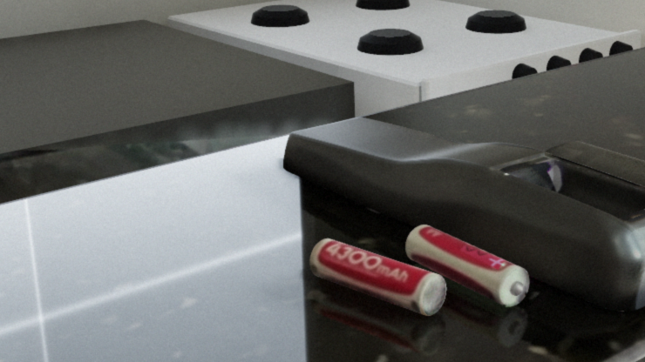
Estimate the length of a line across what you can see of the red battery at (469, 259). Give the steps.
Actual span ≈ 1.4 cm
Opposite edges: (458, 282), (476, 247)
Span in the image = √((476 − 458)² + (282 − 247)²) = 39 px
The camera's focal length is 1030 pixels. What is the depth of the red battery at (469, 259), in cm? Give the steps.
Distance = focal length × actual span ÷ span in the image = 1030 × 1.4 ÷ 39 = 37.0 cm
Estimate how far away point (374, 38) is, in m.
1.446
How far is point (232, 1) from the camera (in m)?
1.825
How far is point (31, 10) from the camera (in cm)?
159.2
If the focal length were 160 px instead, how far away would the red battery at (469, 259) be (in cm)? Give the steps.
Distance = focal length × actual span ÷ span in the image = 160 × 1.4 ÷ 39 = 5.7 cm
